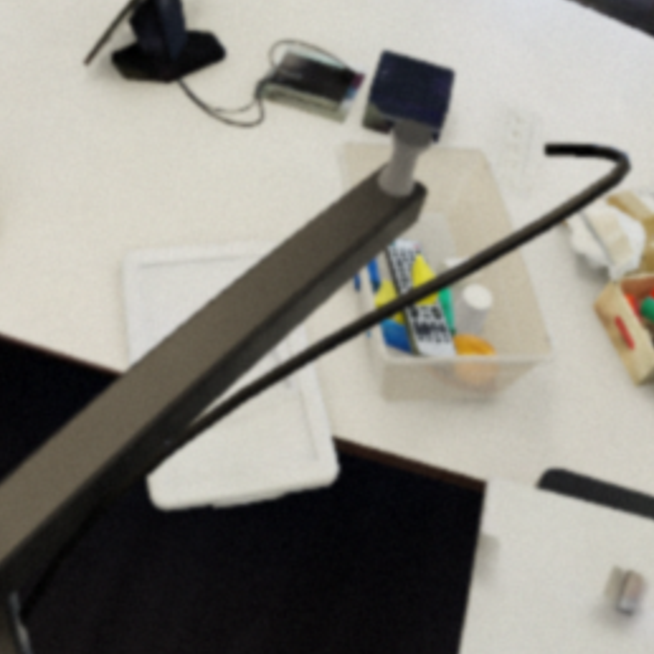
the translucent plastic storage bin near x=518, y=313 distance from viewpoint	92.2 centimetres
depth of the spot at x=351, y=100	121.8 centimetres
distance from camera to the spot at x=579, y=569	66.6 centimetres
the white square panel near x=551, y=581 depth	65.5 centimetres
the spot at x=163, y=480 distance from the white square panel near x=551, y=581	39.6 centimetres
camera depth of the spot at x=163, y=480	80.4 centimetres
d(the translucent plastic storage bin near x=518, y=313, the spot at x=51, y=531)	74.4 centimetres
